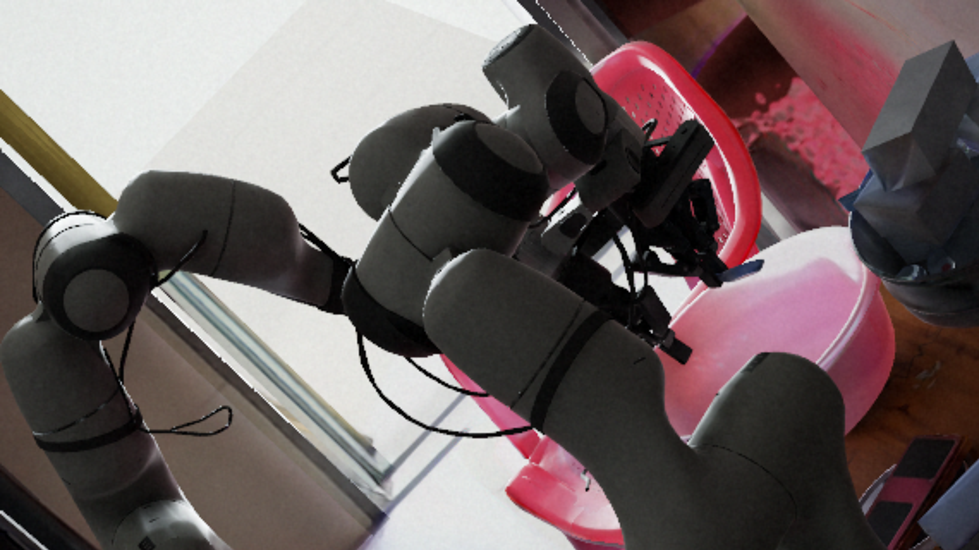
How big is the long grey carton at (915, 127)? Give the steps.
Physical size ~ 16.1 cm
Edge pixels: (884, 190), (956, 46)
Apparent size = sqrt((956 - 884)**2 + (190 - 46)**2) = 161 px
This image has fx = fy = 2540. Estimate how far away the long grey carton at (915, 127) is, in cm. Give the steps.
Distance = focal length * physical size / apparent size = 2540 * 16.1 / 161 = 254.0 cm
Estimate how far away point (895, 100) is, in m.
2.534
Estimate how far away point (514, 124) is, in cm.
249.9
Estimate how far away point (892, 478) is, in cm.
257.0
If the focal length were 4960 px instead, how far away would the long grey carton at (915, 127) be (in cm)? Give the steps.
Distance = focal length * physical size / apparent size = 4960 * 16.1 / 161 = 496.0 cm
